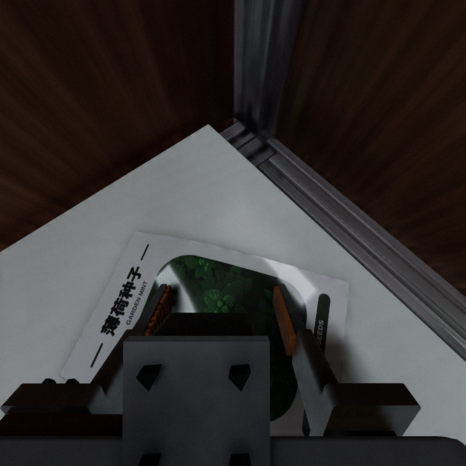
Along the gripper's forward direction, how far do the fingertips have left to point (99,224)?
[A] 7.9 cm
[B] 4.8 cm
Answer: B
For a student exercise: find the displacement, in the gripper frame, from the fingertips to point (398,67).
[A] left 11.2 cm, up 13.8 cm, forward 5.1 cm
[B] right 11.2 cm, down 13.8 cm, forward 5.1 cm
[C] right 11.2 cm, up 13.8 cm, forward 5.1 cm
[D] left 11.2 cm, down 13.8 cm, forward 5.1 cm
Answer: C
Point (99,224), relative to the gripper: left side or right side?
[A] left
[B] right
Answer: A
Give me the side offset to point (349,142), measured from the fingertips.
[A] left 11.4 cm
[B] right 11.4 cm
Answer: B
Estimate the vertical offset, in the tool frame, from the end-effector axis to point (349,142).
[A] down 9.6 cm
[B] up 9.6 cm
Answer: B
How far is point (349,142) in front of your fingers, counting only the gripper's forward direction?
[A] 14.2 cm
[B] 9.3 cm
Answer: B
